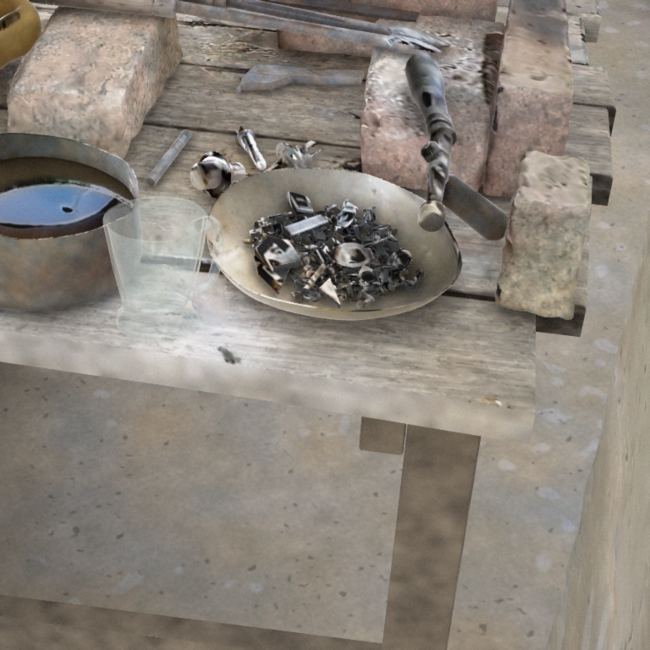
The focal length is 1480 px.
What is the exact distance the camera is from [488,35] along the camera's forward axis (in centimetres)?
135.0

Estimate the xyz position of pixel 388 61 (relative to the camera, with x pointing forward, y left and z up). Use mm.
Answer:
(1310, -56, 233)

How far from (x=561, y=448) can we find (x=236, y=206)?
1.073 meters

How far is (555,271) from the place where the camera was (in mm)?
1103

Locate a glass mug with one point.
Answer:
[152,239]

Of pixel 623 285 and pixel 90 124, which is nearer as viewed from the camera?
pixel 90 124

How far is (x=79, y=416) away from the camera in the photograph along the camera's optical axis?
2152 millimetres

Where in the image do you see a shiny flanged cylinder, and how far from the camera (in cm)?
(213, 174), 121.6 cm

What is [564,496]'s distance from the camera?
6.811 ft

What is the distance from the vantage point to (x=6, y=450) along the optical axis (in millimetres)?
2093

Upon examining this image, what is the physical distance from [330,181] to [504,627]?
865 millimetres

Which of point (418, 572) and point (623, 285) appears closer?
point (418, 572)

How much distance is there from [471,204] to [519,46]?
0.166 metres

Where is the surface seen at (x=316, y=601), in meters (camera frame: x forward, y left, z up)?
(1.913, 0.010, -0.357)

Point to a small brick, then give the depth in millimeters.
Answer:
[542, 227], 1083 millimeters

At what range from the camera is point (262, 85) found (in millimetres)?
1375

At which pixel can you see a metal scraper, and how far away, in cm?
(278, 74), 138.6 cm

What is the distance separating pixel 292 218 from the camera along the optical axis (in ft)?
3.949

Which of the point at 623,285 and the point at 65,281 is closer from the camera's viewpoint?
the point at 65,281

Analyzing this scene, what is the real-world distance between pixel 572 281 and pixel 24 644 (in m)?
0.760

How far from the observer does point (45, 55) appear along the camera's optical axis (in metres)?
1.279
